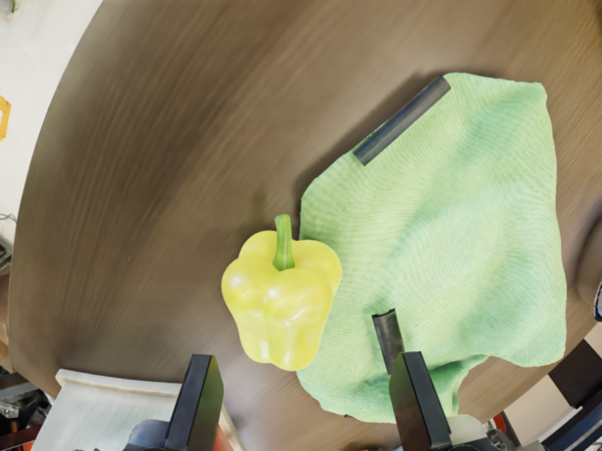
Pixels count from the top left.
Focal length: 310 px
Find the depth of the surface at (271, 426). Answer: ~8.4 inches
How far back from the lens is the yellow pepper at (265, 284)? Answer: ~4.2 inches
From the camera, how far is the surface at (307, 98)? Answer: ~4.7 inches
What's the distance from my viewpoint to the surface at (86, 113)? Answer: ~4.5 inches
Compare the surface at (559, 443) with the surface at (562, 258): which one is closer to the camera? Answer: the surface at (562, 258)
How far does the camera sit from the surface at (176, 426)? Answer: ~2.6 inches
